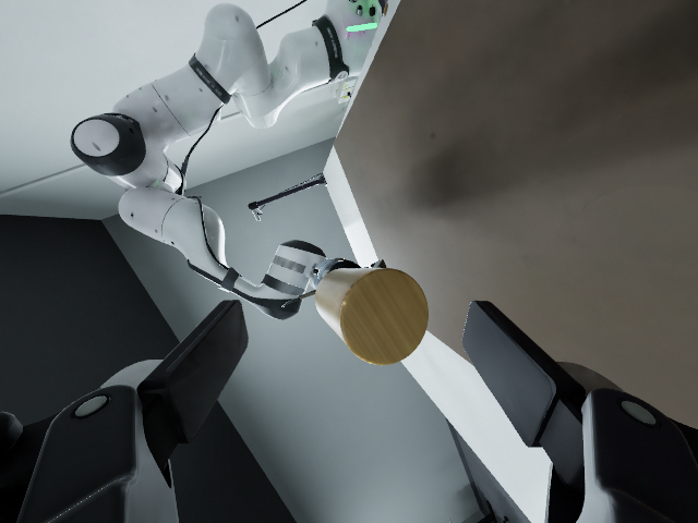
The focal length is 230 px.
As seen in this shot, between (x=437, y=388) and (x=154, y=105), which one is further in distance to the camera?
(x=437, y=388)

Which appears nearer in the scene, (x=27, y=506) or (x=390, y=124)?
(x=27, y=506)

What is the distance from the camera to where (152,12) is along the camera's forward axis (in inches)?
30.44

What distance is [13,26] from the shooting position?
669 mm

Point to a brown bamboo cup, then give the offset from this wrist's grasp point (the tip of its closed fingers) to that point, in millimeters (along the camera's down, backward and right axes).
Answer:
[362, 320], offset (29, -78, 8)

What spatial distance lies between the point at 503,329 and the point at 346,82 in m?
1.845

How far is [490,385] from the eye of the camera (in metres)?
0.072

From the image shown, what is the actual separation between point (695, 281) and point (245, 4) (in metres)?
1.401

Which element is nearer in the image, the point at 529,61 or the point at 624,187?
the point at 624,187

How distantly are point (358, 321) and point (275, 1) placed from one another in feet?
4.408

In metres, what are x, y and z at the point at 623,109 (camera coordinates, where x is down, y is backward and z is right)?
(-0.132, -0.196, 0.238)

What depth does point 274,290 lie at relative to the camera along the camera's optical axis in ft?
1.564

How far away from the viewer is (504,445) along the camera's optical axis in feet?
2.209

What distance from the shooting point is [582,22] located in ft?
0.643

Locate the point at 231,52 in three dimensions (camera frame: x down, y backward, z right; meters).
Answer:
(-0.420, -0.454, -0.236)

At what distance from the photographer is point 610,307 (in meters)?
0.269

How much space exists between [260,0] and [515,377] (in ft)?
4.535

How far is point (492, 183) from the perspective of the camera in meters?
0.343
